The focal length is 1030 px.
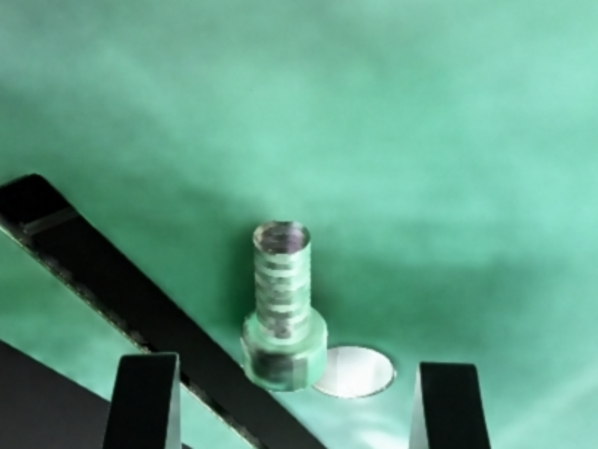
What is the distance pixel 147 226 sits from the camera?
14.0cm

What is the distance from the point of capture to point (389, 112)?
0.404 feet

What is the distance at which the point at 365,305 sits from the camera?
151mm

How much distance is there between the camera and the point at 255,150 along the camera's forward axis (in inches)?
5.06

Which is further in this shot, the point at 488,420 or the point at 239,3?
the point at 488,420

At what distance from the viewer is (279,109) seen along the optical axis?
4.86 inches

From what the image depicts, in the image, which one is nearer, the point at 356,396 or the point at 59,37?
the point at 59,37

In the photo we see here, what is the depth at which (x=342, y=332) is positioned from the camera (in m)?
0.156

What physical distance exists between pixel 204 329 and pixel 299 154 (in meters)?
0.040

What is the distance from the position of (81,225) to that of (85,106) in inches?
0.94

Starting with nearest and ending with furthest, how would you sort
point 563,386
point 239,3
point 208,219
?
point 239,3
point 208,219
point 563,386

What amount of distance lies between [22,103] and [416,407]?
0.061m

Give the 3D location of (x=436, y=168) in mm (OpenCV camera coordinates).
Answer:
(17, -7, 130)

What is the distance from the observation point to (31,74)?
12.1cm

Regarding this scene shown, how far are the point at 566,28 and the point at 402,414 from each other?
0.264 ft

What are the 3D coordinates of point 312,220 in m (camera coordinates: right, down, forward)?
(0.002, 0.000, 0.138)

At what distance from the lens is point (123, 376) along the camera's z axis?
123mm
